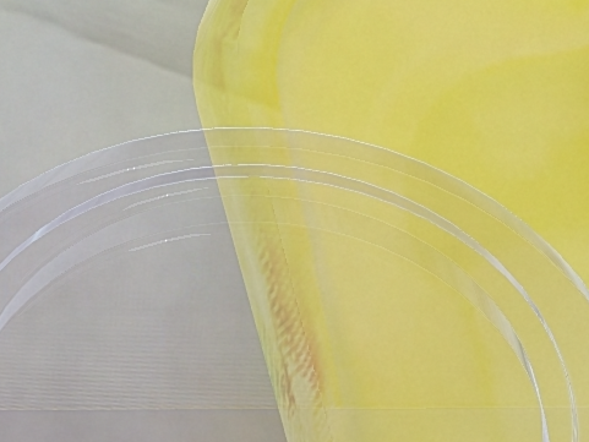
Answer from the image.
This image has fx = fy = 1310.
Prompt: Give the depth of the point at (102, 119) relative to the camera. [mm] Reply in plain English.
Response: 167 mm from the camera.

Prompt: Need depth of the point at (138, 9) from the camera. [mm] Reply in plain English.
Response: Around 161 mm.

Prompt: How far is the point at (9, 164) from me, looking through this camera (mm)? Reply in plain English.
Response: The camera is 171 mm from the point at (9, 164).

